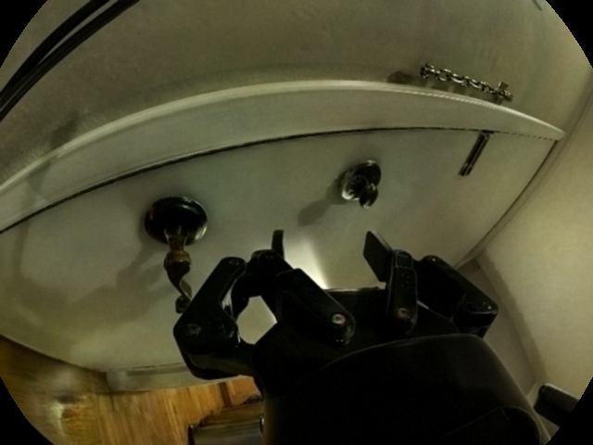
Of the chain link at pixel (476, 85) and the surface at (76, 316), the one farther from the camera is the surface at (76, 316).
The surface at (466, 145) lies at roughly 26 cm from the camera.
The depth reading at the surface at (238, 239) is 26 cm.
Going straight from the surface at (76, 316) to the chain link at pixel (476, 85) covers 72 cm.
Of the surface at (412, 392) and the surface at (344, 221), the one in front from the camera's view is the surface at (412, 392).
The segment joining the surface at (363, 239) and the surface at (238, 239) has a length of 21 cm.
